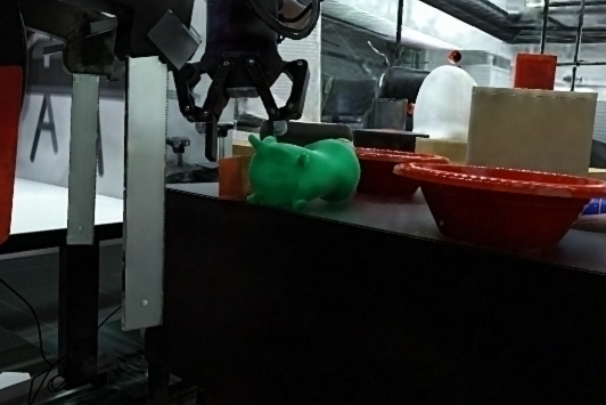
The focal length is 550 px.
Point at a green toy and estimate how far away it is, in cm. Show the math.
Position in the image: (276, 175)
Opposite edges: (248, 171), (359, 176)
Size in the image = √((359 - 248)² + (176 - 171)²) = 111 px
Actual size ≈ 10.8 cm
Distance = focal length × actual size / size in the image = 550 × 10.8 / 111 = 53.5 cm
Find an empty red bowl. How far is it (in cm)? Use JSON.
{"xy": [523, 196], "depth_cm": 36.9}
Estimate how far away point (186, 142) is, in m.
1.022
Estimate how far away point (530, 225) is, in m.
0.384
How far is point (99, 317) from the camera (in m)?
2.178
